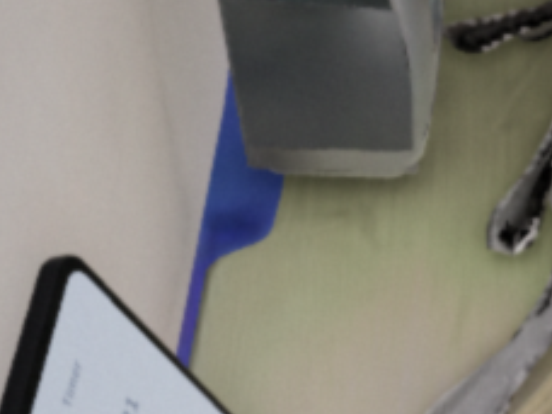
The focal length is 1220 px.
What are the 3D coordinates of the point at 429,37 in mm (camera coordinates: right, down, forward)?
(65, -71, 521)

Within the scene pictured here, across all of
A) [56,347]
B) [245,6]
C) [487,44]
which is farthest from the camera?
[487,44]

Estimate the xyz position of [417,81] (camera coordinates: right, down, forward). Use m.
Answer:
(0.059, -0.052, 0.513)

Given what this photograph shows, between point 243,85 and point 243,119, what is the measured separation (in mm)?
22

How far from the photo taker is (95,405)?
374mm

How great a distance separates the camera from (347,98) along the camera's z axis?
52.2cm

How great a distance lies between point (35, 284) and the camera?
371 mm

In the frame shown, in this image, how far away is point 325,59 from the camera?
0.51 meters

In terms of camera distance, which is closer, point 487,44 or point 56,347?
point 56,347

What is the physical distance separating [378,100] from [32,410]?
232 millimetres

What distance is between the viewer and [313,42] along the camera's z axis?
0.50m

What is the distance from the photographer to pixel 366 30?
0.49m

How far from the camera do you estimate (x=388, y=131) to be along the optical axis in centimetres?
53.6

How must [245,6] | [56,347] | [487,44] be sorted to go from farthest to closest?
[487,44]
[245,6]
[56,347]

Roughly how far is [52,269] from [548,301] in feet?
0.79

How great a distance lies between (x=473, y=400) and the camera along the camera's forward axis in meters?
0.49

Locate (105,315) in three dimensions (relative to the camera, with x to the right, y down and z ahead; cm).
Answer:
(-5.4, 3.5, 38.7)

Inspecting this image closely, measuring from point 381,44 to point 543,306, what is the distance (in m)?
0.13

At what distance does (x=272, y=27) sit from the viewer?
496mm

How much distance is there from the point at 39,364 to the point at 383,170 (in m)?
0.25

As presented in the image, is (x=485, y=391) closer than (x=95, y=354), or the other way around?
(x=95, y=354)
